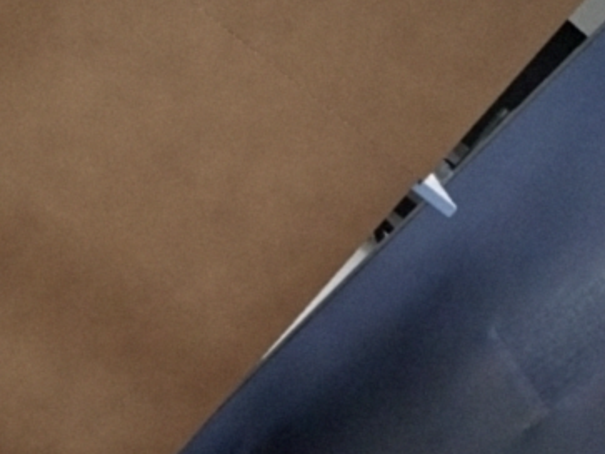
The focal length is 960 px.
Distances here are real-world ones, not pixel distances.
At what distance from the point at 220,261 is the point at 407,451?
267 millimetres

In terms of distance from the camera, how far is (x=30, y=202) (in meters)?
0.740

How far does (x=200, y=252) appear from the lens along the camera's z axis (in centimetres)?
76.8

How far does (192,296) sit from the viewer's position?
2.562 feet

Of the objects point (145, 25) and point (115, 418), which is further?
point (115, 418)

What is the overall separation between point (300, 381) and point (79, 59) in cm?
57.6

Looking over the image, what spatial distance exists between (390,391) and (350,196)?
11.68 inches

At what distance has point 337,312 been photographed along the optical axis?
1208mm

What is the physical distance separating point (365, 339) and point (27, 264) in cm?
46.1

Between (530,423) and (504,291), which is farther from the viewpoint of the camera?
(504,291)

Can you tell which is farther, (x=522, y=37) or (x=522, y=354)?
(x=522, y=354)

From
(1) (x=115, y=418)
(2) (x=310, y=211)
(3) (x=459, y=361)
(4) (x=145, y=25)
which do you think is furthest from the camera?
(3) (x=459, y=361)

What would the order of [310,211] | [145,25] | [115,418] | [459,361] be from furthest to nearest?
[459,361]
[115,418]
[310,211]
[145,25]

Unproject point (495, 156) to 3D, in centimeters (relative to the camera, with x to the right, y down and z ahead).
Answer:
(22.9, -8.5, 115.5)

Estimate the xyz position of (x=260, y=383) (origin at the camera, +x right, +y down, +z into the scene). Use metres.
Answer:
(-0.054, 0.202, 1.247)

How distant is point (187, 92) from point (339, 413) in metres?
0.454

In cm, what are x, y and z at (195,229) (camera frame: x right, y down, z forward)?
(-8.5, 0.2, 76.0)

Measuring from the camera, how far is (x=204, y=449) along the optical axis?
124.6 centimetres

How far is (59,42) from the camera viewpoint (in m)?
0.697

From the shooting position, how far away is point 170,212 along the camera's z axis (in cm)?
75.3

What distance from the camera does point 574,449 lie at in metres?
0.728

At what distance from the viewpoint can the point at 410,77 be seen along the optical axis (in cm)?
73.1

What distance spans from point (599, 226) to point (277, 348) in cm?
51.3
